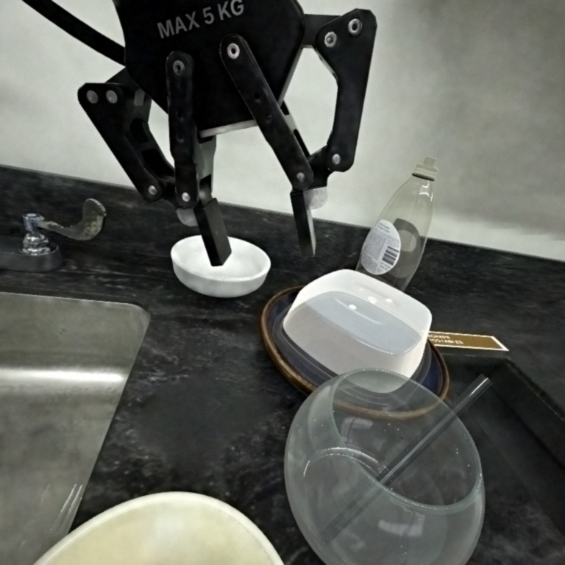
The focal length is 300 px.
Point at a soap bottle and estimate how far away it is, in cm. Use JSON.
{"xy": [381, 254], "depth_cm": 46.7}
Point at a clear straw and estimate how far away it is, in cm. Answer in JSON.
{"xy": [447, 414], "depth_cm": 18.8}
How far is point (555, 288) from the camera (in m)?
0.65
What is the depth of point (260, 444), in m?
0.25
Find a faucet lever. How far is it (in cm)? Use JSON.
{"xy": [94, 226], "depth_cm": 35.9}
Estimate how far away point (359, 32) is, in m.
0.12
